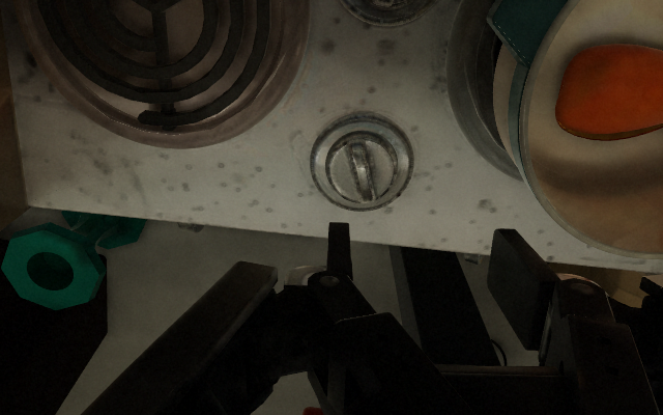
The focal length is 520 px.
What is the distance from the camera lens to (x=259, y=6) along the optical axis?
0.226 m

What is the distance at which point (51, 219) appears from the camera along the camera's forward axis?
0.927m

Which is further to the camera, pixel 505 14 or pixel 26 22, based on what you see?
pixel 26 22

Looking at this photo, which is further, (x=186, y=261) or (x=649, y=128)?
(x=186, y=261)

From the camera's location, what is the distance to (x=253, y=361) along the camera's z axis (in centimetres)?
12.2

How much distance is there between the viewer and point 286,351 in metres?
0.124

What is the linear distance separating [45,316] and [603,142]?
0.796 metres

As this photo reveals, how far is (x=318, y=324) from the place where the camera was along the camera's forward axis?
0.393ft

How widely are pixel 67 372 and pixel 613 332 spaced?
3.083ft

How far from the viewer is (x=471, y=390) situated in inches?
3.62

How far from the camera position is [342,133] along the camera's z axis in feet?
0.859

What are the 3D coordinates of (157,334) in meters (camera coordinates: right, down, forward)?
(-0.342, 0.250, 1.029)

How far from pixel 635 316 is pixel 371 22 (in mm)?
170

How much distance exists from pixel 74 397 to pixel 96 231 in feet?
1.576

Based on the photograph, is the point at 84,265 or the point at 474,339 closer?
the point at 474,339

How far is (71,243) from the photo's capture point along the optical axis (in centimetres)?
71.8

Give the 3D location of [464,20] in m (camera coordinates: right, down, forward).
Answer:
(0.060, -0.084, 0.236)
